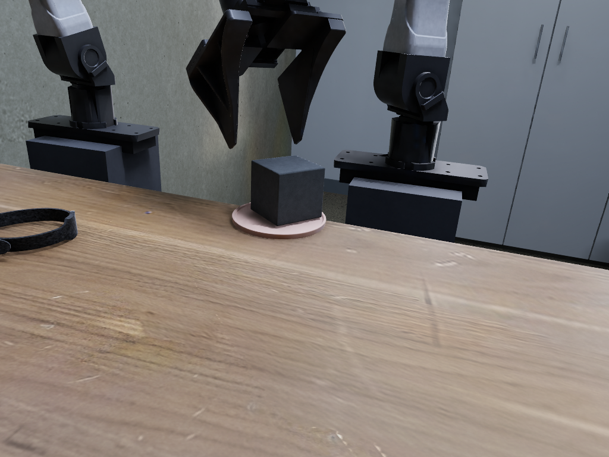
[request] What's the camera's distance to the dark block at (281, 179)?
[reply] About 44.4 cm from the camera.
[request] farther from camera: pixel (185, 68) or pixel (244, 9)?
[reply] Probably pixel (185, 68).
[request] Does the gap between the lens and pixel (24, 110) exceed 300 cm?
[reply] No
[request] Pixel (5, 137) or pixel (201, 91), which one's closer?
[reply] Pixel (201, 91).
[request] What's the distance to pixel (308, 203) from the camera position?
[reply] Close to 47.3 cm.
